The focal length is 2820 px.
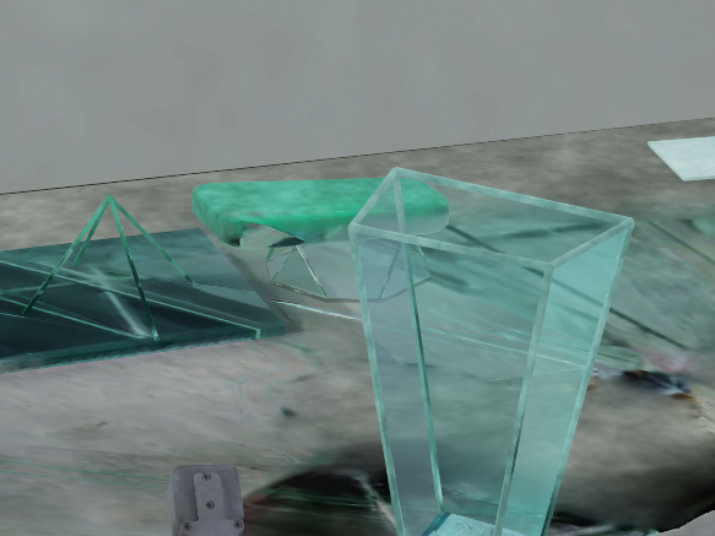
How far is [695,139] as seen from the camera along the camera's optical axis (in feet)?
9.67

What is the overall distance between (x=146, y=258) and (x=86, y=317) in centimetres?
14.8

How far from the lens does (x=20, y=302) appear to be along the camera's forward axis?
2.50 metres

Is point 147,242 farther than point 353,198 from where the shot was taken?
Yes

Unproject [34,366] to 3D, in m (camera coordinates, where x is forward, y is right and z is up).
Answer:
(2.380, -0.272, -0.083)

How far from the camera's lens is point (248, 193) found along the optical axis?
242.9cm

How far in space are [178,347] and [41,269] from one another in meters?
0.21

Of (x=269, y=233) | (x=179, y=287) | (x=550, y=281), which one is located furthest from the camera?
(x=179, y=287)

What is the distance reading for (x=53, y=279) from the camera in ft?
8.36

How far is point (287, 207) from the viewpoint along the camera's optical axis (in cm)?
239.6

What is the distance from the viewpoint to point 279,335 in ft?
8.04

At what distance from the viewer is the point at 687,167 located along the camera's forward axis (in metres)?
2.87

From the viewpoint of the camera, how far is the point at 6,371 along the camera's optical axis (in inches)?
93.40

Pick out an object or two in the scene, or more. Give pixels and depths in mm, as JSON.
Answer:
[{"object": "white tile", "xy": [697, 161], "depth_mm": 2884}, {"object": "tapered glass container", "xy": [526, 319], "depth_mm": 1734}]

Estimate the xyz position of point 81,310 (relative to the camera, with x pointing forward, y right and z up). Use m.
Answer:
(2.479, -0.242, -0.038)

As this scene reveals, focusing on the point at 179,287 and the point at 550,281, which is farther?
the point at 179,287

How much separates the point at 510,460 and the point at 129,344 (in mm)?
701

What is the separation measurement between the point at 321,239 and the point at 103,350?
20.9 cm
